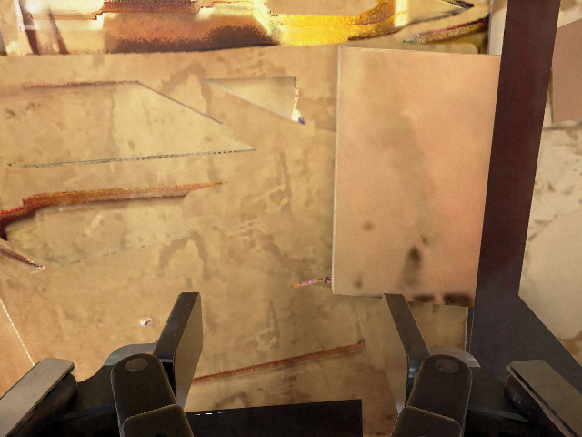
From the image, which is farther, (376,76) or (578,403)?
(376,76)

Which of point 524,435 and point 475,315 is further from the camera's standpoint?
point 475,315

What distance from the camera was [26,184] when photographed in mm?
284

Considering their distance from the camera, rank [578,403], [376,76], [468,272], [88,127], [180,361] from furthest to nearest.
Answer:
1. [468,272]
2. [88,127]
3. [376,76]
4. [180,361]
5. [578,403]

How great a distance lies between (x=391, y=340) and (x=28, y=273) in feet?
0.830

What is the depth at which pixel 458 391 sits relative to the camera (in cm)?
10.6

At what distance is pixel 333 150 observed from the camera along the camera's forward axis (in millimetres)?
277

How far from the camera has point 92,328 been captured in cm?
31.8

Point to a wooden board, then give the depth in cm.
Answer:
(429,255), 28.8 cm

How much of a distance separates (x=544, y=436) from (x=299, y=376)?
0.787 ft

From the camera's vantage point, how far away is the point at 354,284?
295mm

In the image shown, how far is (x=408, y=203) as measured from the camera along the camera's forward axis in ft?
0.908

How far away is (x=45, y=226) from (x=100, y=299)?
0.057 meters

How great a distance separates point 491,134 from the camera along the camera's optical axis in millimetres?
263

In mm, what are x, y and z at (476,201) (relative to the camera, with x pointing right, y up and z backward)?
(106, 10, -276)

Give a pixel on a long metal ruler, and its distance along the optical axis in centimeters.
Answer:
(531, 28), 24.3 centimeters

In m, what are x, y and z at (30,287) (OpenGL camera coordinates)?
(-0.166, -0.044, -0.307)

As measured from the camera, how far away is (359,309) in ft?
1.031

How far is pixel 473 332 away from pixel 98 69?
0.272 metres
